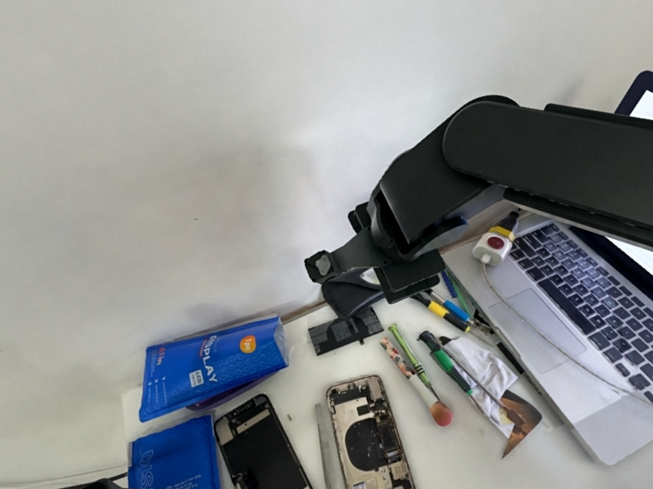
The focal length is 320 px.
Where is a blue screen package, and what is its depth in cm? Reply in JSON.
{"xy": [173, 369], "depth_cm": 35.9}
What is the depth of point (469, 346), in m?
0.43
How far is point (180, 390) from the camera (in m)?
0.35
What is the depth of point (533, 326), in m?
0.41
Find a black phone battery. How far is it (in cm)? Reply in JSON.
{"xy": [322, 344], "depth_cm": 44.2}
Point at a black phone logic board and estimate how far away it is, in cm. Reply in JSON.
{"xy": [385, 422], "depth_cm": 38.3}
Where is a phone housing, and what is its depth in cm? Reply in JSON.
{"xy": [375, 483], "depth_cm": 35.2}
